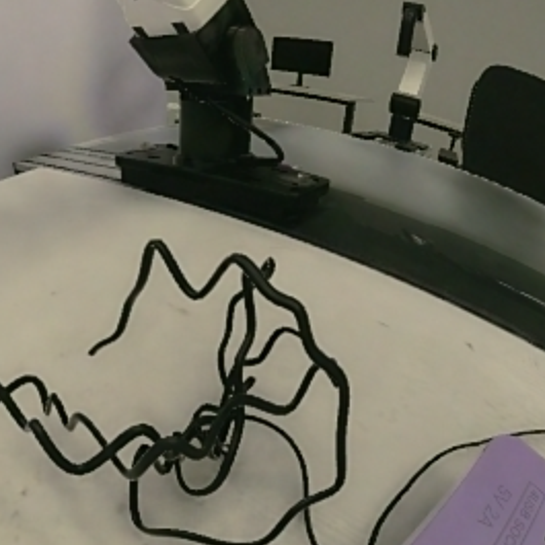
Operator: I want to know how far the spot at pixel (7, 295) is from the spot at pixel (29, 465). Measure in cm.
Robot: 11.9
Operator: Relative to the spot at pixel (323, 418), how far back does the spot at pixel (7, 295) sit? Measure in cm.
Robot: 4.4
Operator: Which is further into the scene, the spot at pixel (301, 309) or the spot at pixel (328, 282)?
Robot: spot at pixel (328, 282)
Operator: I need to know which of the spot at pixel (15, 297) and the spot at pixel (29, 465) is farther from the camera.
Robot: spot at pixel (15, 297)
